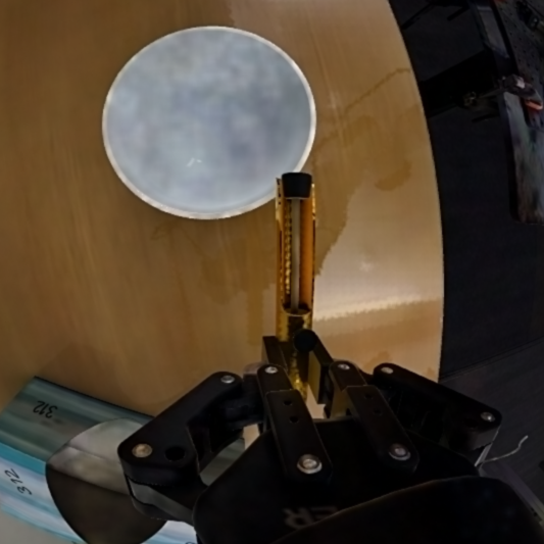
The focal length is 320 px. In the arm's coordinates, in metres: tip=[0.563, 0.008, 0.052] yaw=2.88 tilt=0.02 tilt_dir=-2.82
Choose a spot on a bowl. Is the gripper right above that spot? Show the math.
Bowl: at (239, 112)
Where the gripper would land: (267, 304)
Gap right in the picture ≈ -0.021 m
Gap up in the picture ≈ 0.155 m
Picture right, in the arm's axes = (cos(yaw), sin(yaw)) = (cos(2.88), sin(2.88)) = (-0.966, 0.259)
Picture up, in the arm's axes = (-sin(yaw), cos(yaw)) = (-0.259, -0.966)
Move = gap right × picture right + gap up × picture up = -0.021 × (-0.966, 0.259) + 0.155 × (-0.259, -0.966) = (-0.020, -0.155) m
New position = tip + move = (0.563, 0.008) + (-0.020, -0.155) = (0.543, -0.147) m
Length of the move = √((-0.020)² + (-0.155)²) = 0.156 m
Lined up (within 0.02 m)? 0.156 ≥ 0.02, so no
